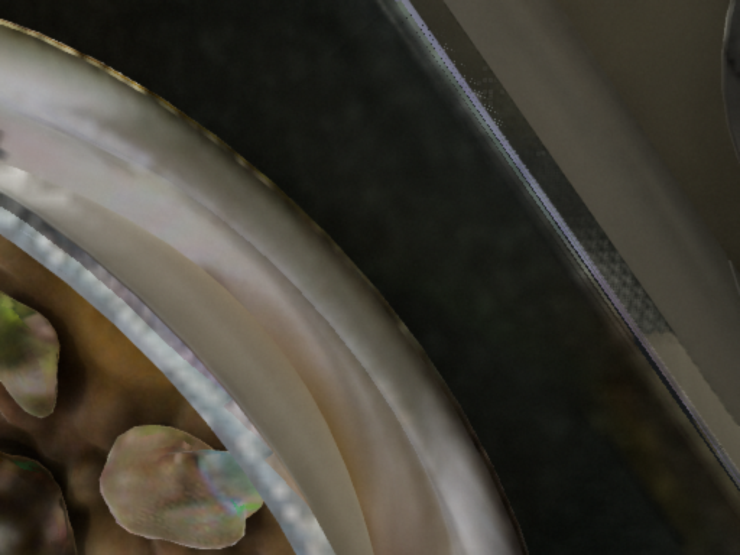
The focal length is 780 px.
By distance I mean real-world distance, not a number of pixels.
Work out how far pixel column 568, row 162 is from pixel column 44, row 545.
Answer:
About 29.0 cm.
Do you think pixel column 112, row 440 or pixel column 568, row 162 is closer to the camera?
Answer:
Pixel column 112, row 440.
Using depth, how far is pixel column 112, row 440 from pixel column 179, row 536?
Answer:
About 2.0 cm.
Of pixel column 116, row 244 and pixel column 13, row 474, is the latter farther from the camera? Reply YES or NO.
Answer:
YES.
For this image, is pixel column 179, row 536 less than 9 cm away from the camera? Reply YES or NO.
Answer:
NO.
